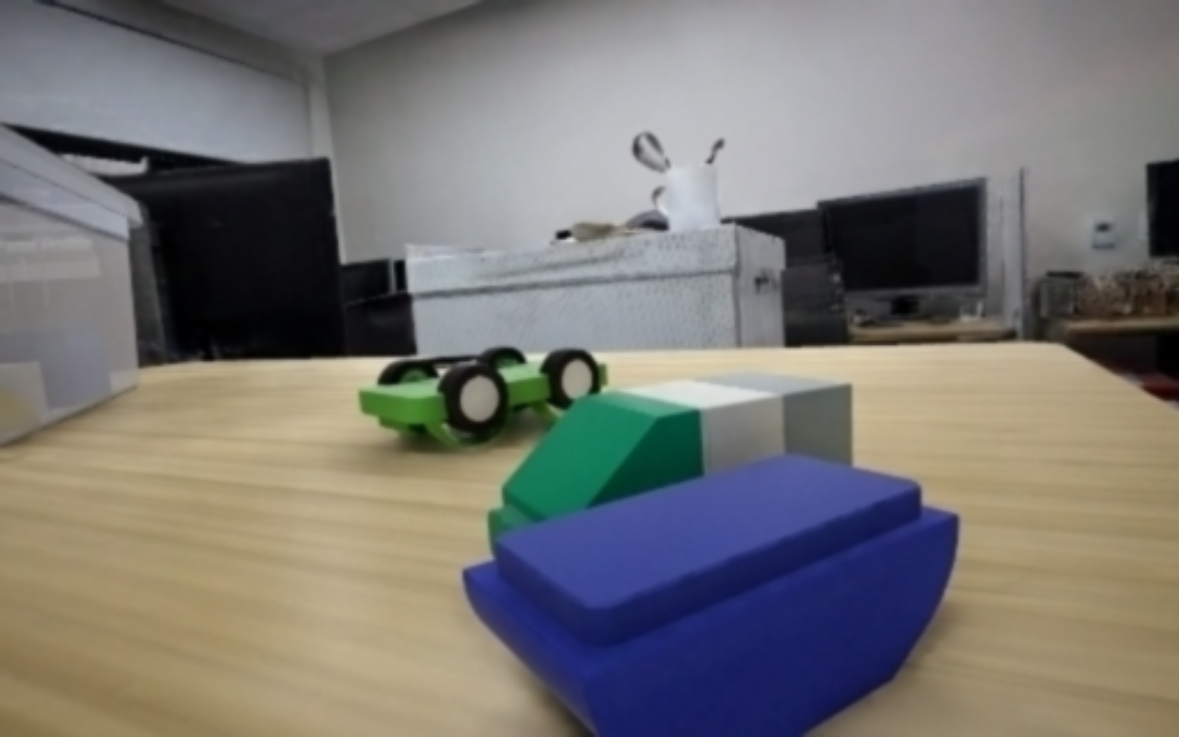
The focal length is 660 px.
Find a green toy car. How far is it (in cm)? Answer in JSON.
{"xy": [413, 381], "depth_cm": 27.2}
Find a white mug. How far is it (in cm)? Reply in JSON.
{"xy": [696, 201], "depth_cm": 82.9}
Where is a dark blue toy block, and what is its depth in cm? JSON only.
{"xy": [701, 581], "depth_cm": 7.2}
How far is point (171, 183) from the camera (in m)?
1.067
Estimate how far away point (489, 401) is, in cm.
24.2
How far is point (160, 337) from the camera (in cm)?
99.6
